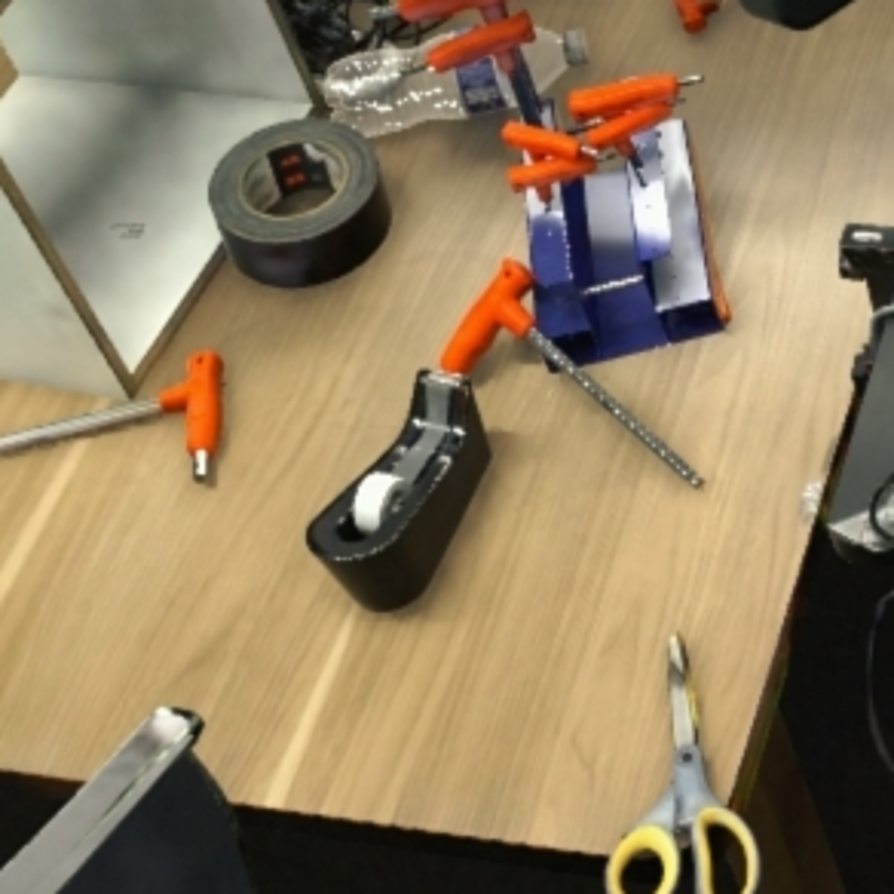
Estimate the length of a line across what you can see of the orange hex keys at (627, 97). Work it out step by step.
Physical size ≈ 9.1 cm
Edges: (570, 111), (703, 80)
Size in the image = √((703 - 570)² + (111 - 80)²) = 137 px
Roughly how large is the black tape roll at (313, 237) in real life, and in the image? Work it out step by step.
Physical size ≈ 12.3 cm
Edges: (220, 229), (382, 176)
Size in the image = √((382 - 220)² + (229 - 176)²) = 170 px
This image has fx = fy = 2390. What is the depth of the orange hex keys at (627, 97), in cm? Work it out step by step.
Distance = focal length × physical size / size in the image = 2390 × 9.1 / 137 = 158.8 cm
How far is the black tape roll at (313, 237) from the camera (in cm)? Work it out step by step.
Distance = focal length × physical size / size in the image = 2390 × 12.3 / 170 = 172.9 cm
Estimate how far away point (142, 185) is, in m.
1.859
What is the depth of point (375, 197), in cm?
173.8
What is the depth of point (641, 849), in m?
1.348
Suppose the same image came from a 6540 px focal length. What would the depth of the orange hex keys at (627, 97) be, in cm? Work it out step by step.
Distance = focal length × physical size / size in the image = 6540 × 9.1 / 137 = 434.4 cm
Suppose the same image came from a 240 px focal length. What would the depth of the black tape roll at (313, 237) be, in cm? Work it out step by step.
Distance = focal length × physical size / size in the image = 240 × 12.3 / 170 = 17.4 cm
